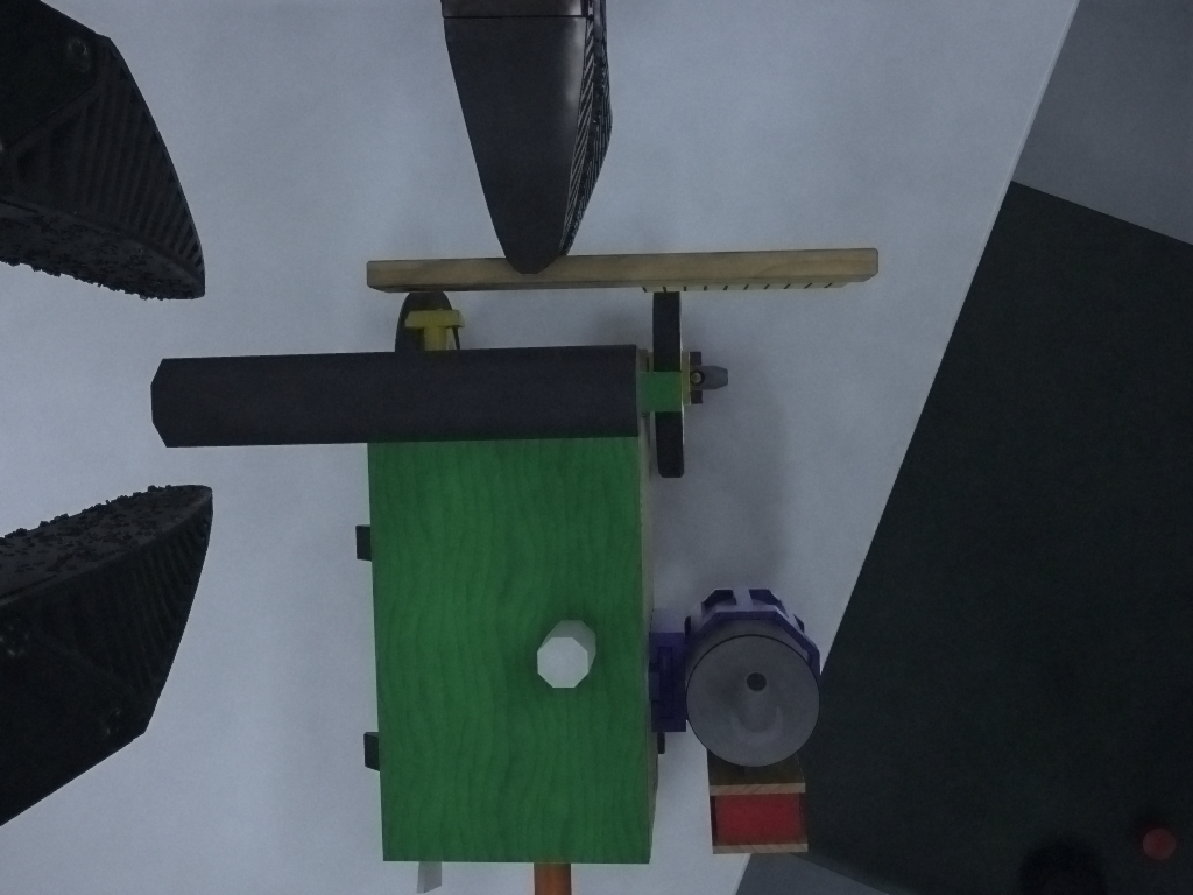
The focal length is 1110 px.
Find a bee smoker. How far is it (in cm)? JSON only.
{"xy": [731, 690], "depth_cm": 35.1}
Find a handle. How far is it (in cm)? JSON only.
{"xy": [277, 397], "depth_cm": 21.6}
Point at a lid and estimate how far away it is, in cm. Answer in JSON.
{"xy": [463, 569], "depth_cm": 37.2}
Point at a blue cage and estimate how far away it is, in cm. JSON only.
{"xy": [683, 641], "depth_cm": 39.4}
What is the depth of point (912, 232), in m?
0.472
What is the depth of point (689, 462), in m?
0.486
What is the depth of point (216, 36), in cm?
49.5
